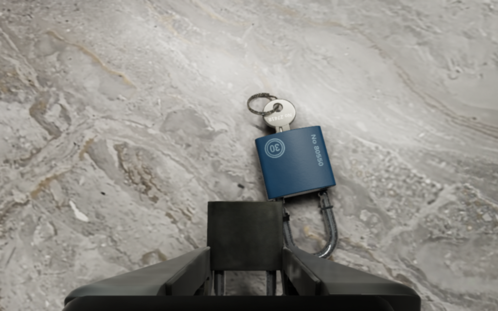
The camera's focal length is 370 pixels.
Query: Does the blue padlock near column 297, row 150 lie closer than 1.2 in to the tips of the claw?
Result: No.
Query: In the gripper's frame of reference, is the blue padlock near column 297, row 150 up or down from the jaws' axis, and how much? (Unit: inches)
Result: Shift 1.5 in up.
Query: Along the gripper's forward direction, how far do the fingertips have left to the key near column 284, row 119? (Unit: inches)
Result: 2.5 in forward.
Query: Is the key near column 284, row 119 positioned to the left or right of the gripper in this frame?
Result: Hmm, right.
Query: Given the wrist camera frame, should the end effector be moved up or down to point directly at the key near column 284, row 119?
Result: Up in the wrist-cam view.
